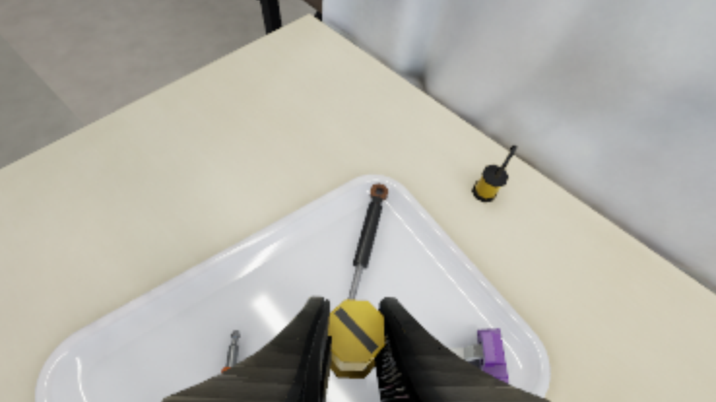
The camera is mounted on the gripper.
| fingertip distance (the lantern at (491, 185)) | 18.7 centimetres |
